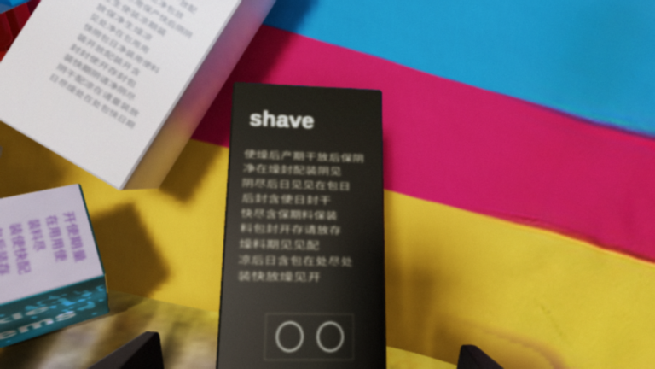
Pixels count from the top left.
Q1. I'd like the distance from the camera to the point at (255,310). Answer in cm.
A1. 10.9 cm

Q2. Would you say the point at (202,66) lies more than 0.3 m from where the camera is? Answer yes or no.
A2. no

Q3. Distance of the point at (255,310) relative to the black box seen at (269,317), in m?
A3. 0.004 m

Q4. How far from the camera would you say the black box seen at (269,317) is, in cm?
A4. 10.9 cm

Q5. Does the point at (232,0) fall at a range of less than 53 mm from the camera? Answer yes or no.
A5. no

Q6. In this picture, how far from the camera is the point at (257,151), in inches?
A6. 4.6 in

